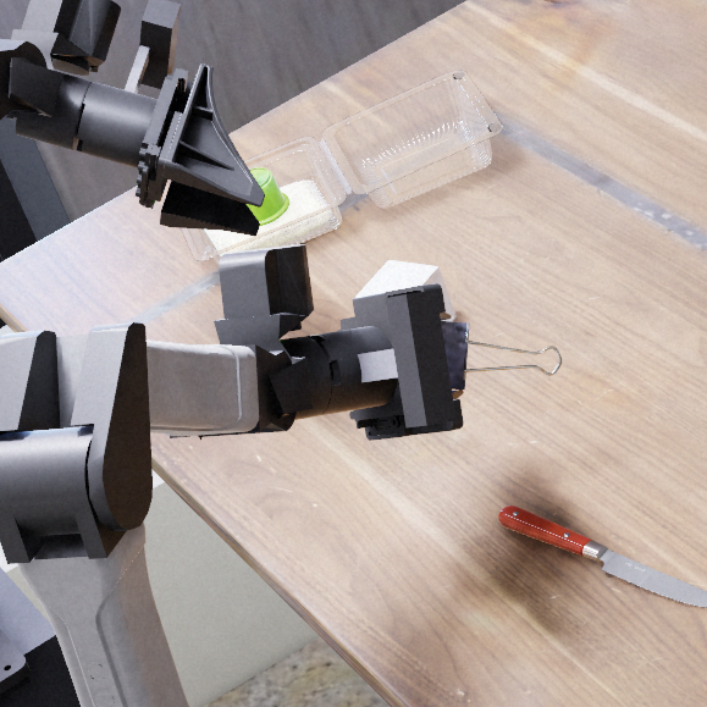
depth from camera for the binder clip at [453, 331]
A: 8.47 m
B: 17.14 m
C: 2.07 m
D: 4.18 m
C
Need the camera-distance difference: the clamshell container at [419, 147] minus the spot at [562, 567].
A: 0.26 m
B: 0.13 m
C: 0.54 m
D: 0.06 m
C
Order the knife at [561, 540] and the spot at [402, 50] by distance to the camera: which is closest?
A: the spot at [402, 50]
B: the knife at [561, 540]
B
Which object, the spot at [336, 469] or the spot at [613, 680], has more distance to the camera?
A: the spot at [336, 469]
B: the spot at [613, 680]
A
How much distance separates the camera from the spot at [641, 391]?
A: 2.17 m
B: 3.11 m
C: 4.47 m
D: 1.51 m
A
